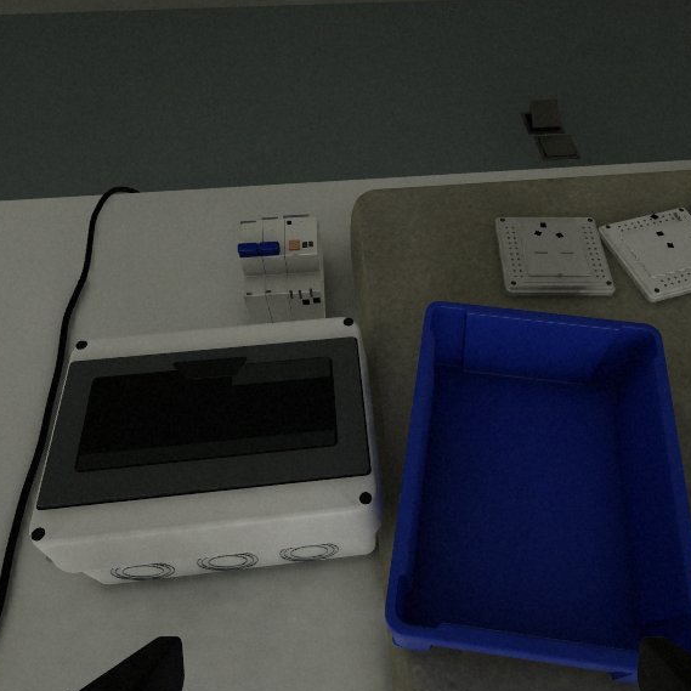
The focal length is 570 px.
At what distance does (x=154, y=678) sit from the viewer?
0.318 feet

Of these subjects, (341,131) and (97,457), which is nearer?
(97,457)

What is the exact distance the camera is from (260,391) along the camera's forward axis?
361 millimetres

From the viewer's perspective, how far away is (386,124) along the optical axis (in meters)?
1.86

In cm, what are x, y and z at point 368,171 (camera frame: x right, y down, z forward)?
(7.2, -51.5, 172.2)

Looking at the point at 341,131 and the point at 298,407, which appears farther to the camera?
the point at 341,131

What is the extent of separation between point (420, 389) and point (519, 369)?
99mm

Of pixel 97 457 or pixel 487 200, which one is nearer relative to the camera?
pixel 97 457

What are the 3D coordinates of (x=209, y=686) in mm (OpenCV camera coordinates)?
(-83, 209, 351)

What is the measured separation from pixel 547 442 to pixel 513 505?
0.165ft

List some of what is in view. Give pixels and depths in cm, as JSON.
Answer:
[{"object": "white distribution box", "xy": [222, 439], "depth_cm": 34.3}, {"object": "blue container", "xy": [537, 468], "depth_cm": 34.8}, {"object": "white circuit breaker", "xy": [273, 289], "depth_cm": 47.5}, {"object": "white socket panel", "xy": [653, 264], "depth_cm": 44.3}]

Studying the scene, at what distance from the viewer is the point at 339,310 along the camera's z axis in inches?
20.59

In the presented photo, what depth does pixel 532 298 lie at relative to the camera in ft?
1.45

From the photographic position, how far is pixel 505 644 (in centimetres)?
24.0

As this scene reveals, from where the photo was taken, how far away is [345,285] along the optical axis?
0.54 m

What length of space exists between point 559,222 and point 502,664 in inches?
13.55

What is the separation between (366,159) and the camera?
1.76m

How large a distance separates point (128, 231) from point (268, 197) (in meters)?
0.14
